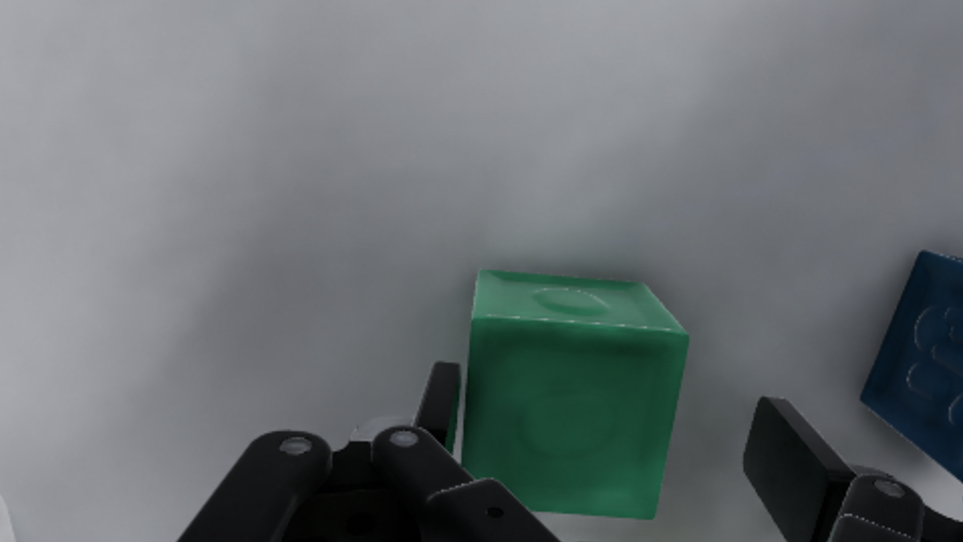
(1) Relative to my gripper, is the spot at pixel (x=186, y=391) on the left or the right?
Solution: left
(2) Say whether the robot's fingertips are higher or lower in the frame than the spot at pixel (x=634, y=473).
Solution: higher
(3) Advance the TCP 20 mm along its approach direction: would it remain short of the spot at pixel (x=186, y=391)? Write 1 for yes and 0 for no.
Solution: 1
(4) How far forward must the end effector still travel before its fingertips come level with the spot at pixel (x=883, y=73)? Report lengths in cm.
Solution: 4.7 cm
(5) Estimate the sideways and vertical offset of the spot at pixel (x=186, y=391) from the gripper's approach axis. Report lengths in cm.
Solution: left: 13.5 cm, down: 2.0 cm
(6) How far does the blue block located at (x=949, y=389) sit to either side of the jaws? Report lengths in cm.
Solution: right: 10.1 cm
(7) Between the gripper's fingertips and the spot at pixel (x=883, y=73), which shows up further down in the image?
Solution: the gripper's fingertips
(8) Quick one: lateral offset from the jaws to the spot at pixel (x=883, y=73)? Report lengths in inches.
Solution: right: 3.3 in
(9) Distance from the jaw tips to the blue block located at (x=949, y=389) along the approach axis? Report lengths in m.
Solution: 0.012 m
